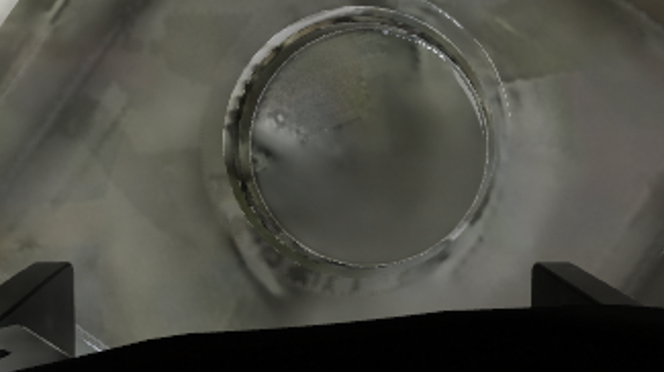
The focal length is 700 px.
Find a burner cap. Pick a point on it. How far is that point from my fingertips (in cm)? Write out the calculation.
Where the fingertips would meet: at (298, 294), depth ≈ 14.6 cm
Burner cap: at (334, 113), depth ≈ 18.7 cm
Ahead = object depth − fingertip depth = 18.7 − 14.6 = 4.1 cm
Right of the fingertips ≈ 1.1 cm
Down from the fingertips ≈ -3.7 cm
Total distance = √(ahead² + right² + down²) = √(4.1² + 1.1² + (-3.7)²) = 5.6 cm
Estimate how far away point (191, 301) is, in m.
0.221
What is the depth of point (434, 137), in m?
0.188
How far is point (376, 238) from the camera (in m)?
0.189
